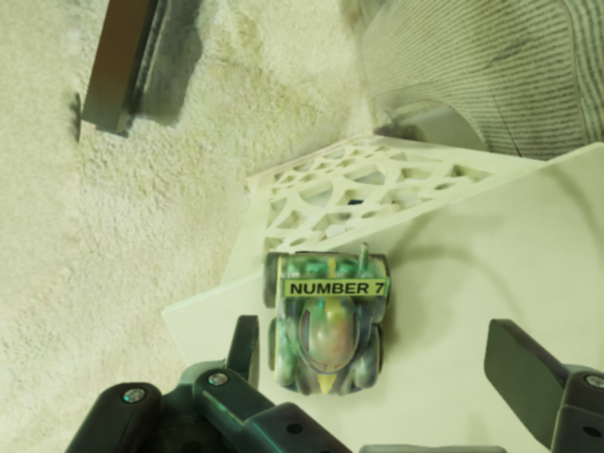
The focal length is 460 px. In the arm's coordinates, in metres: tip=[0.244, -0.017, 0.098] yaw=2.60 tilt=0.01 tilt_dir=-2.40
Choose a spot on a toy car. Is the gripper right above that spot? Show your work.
Toy car: at (320, 357)
Spot straight below the gripper: (353, 289)
Error right in the picture ~ -0.014 m
Error up in the picture ~ -0.033 m
Picture right, in the arm's axes = (cos(yaw), sin(yaw)) = (cos(2.60), sin(2.60)) = (-0.857, 0.516)
Picture up, in the arm's axes = (-sin(yaw), cos(yaw)) = (-0.516, -0.857)
Move = error right * picture right + error up * picture up = -0.014 * (-0.857, 0.516) + (-0.033) * (-0.516, -0.857) = (0.029, 0.021) m
New position = tip + move = (0.244, -0.017) + (0.029, 0.021) = (0.273, 0.004) m
Distance to move = sqrt(0.029**2 + 0.021**2) = 0.036 m
Lined up (within 0.02 m)? 0.036 >= 0.02, so no
